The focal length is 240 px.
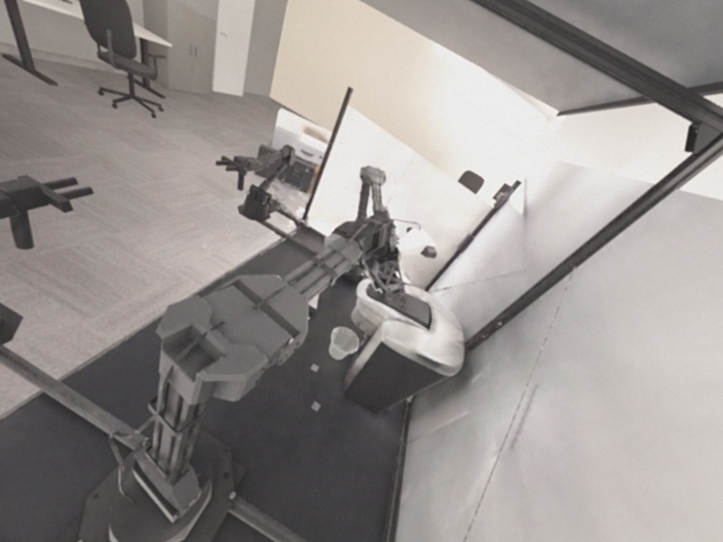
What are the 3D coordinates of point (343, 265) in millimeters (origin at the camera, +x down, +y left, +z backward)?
(-7, 27, -347)

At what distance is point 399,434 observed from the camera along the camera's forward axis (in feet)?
2.29

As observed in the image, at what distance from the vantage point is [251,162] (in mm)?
908

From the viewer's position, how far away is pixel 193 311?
0.687 ft

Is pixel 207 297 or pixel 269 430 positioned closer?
pixel 207 297

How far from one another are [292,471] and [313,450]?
61 mm

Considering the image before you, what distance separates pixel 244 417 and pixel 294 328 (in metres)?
0.47

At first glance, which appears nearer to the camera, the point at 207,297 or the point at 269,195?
the point at 207,297

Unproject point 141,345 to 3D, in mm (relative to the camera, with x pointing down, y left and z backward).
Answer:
(185, 540, -579)

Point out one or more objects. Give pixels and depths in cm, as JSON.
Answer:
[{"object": "clear plastic cup", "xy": [344, 341], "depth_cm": 82.8}]

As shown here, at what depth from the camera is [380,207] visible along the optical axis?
981mm

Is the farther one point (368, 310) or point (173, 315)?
point (368, 310)

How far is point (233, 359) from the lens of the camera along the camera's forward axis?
0.636 ft

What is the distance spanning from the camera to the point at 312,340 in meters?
0.81

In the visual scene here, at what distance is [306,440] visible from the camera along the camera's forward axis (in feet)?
1.93

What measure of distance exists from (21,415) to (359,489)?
0.67 metres

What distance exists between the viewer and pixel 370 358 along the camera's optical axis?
23.87 inches

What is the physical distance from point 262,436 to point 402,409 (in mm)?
418
